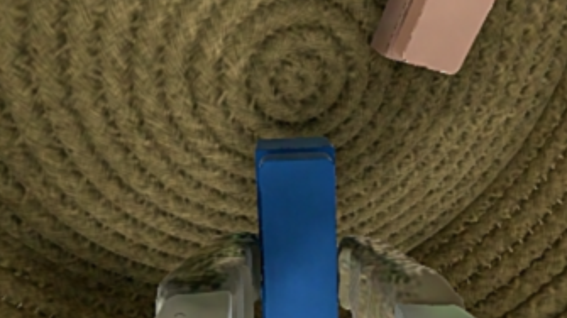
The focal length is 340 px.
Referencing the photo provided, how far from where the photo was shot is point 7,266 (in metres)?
0.101

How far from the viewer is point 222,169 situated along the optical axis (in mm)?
109

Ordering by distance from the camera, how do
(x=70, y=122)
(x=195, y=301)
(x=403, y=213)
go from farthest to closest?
(x=403, y=213) → (x=70, y=122) → (x=195, y=301)

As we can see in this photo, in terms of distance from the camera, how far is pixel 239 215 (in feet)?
0.397

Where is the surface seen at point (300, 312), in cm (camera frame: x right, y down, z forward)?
(0.3, 3.4, 8.6)

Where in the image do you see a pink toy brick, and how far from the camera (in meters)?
[432, 24], 0.077 meters

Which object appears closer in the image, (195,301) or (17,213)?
(195,301)

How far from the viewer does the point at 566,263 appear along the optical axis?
11.7 cm

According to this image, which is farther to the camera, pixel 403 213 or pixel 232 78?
pixel 403 213

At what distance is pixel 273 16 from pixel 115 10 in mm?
37

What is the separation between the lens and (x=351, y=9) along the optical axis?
0.290ft

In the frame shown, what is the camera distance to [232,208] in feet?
0.383

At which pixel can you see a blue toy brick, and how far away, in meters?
[285, 293], 0.085 meters

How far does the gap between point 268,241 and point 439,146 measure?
77 millimetres

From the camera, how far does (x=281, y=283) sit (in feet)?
0.277

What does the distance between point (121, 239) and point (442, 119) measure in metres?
0.112

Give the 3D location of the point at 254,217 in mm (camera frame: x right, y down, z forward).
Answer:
(-11, 19, 123)

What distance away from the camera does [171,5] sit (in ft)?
0.253

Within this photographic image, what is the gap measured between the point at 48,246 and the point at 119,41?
0.069 metres
